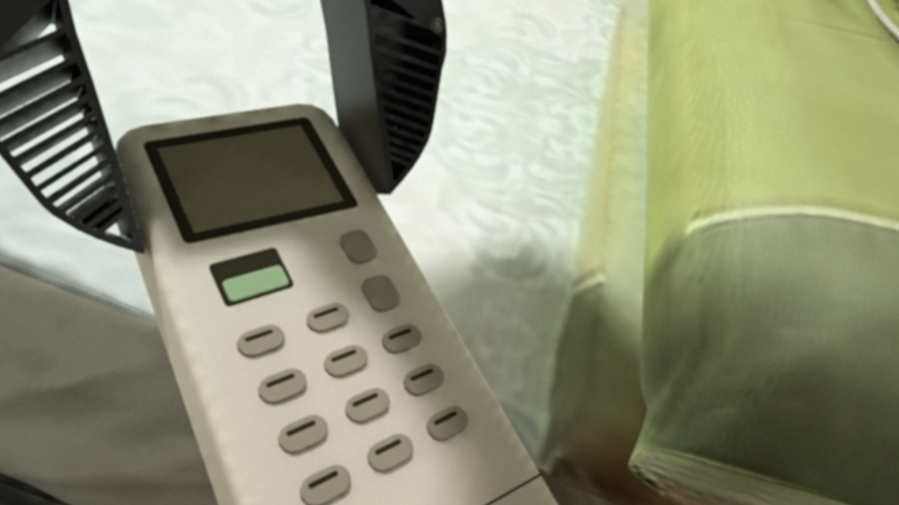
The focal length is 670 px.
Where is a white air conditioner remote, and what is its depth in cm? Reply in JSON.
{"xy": [381, 400], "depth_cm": 13.4}
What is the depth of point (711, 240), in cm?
23.9
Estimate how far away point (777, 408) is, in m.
0.199
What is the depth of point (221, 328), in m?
0.133
